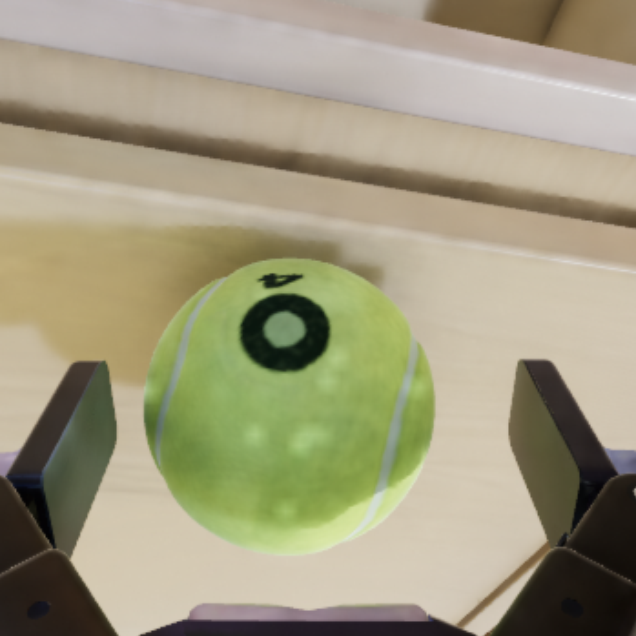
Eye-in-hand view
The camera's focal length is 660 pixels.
For a 0.13 meters opening, is the yellow green ball at [327, 438] narrow enough? (Y/N)

Y

Say the depth of the yellow green ball at [327, 438].

0.122 meters

